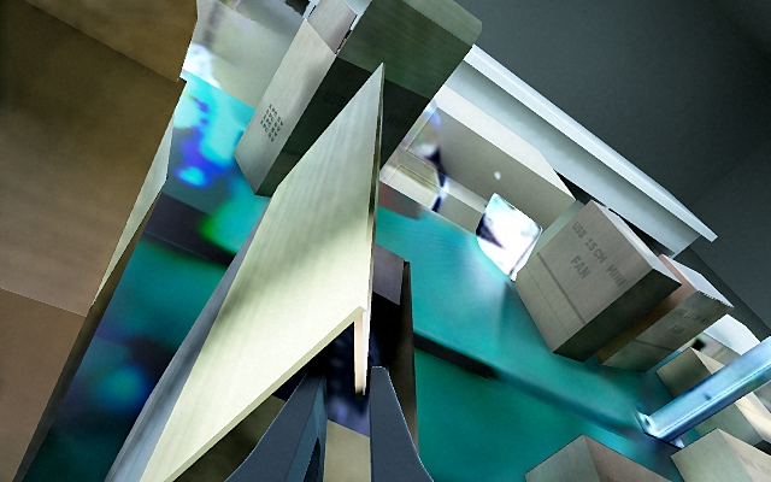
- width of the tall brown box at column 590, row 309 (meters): 0.250
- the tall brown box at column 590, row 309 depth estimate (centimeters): 85.2
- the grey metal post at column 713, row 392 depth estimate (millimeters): 824
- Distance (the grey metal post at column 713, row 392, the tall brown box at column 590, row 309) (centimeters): 24.3
